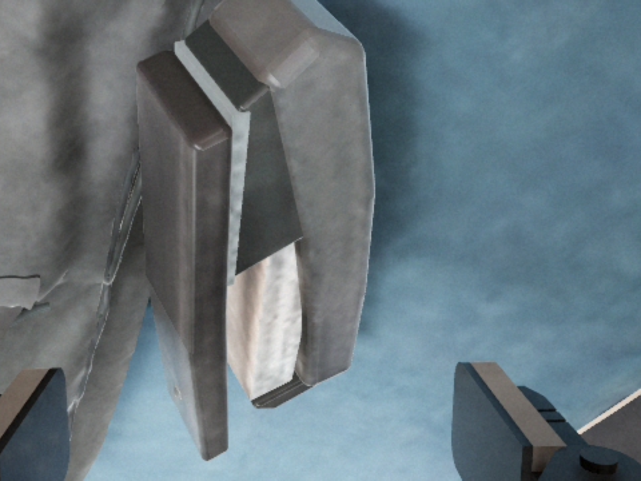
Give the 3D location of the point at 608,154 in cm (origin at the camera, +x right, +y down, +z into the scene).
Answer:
(7.8, -2.4, 21.0)

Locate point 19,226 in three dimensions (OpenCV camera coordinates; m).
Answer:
(-0.066, -0.003, 0.161)

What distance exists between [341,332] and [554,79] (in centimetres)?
8.6

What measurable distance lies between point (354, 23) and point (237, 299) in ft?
0.250

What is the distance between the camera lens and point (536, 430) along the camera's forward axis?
0.385ft

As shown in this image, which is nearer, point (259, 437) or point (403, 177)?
point (403, 177)

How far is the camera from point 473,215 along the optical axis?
220 mm

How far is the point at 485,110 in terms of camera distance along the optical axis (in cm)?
19.8

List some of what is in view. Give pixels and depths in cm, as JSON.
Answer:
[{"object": "black stapler", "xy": [245, 235], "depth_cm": 15.7}]

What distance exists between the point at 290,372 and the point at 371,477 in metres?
0.107

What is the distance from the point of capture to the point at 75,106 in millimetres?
153

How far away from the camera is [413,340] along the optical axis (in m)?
0.252

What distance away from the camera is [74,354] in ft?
0.657

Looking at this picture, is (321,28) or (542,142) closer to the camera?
(321,28)

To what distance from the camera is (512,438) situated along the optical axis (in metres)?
0.117

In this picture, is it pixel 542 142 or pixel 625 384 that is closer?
pixel 542 142

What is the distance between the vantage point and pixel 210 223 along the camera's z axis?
0.145 meters

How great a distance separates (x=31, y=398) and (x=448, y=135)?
126mm
